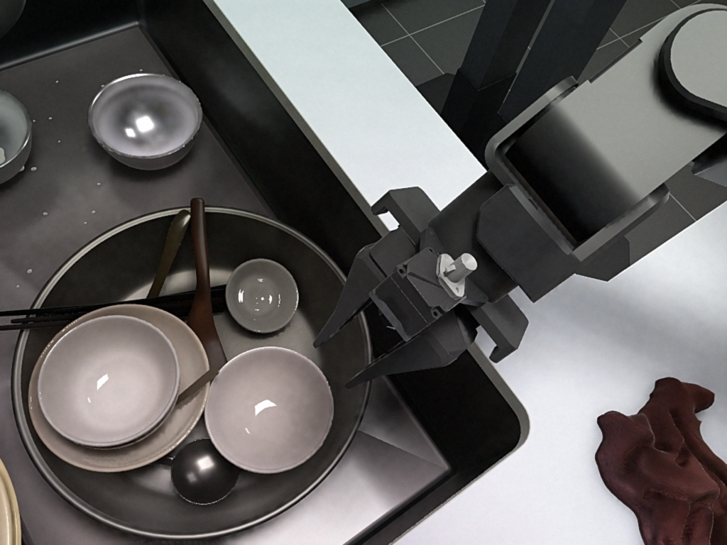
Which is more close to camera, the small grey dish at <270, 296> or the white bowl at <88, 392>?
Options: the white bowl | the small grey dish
the white bowl
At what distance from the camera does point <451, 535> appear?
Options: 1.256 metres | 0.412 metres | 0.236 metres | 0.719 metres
0.412 metres
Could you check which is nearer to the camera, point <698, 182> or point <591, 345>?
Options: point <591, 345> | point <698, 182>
point <591, 345>
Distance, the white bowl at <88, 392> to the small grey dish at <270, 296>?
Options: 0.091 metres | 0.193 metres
0.193 metres
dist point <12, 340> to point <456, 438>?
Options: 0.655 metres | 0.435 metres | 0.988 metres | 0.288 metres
0.435 metres
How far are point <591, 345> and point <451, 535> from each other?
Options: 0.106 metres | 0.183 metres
0.183 metres
